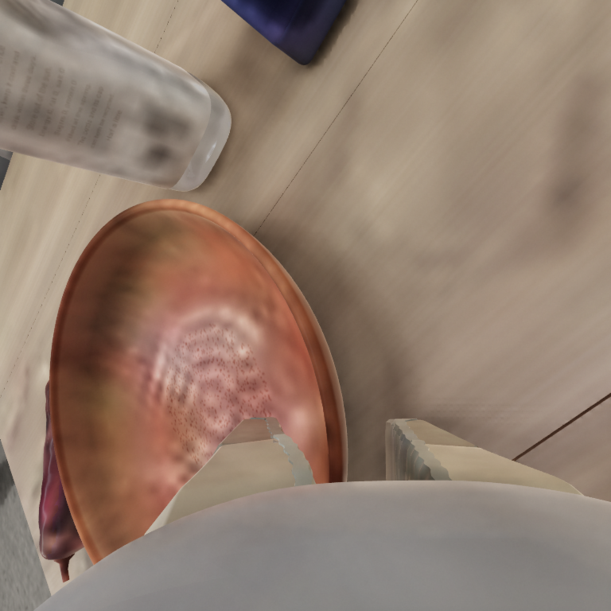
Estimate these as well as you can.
Is the spot at (362, 276) at a shallower depth than the spot at (438, 590)? No.
Is it the case that the spot at (584, 482) is closer to the camera than the spot at (44, 243)? Yes.
Distance of the spot at (215, 436) from the lens in mm? Just the number. 237
If you measured straight from the spot at (44, 243) to the spot at (215, 436) with a ruler, what would you get in mm? Just the number. 266
What's the z-distance of the spot at (608, 210) from the camera in mm? Just the number. 138
Report the depth value at the spot at (554, 422). (Unit: mm) Just the number. 148
